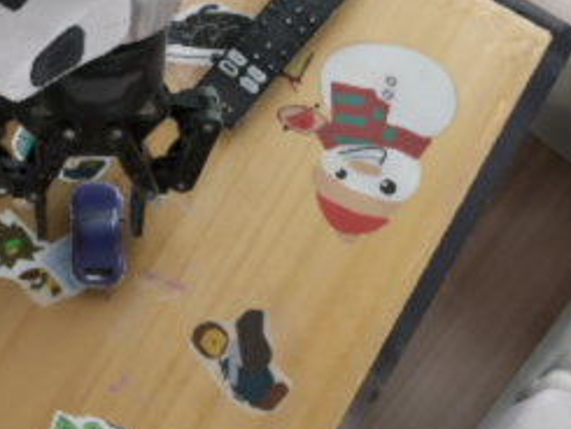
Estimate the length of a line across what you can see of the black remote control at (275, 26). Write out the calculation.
Physical size ~ 3.7 cm
Edges: (258, 12), (301, 48)
Size in pixels = sqrt((301 - 258)**2 + (48 - 12)**2) = 56 px
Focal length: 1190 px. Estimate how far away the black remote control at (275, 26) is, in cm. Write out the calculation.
Depth = focal length * physical size / size in pixels = 1190 * 3.7 / 56 = 78.6 cm
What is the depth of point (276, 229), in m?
0.751
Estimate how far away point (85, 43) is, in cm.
52.9
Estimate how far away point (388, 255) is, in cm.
75.4
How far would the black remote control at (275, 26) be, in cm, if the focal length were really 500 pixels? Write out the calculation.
Depth = focal length * physical size / size in pixels = 500 * 3.7 / 56 = 33.0 cm
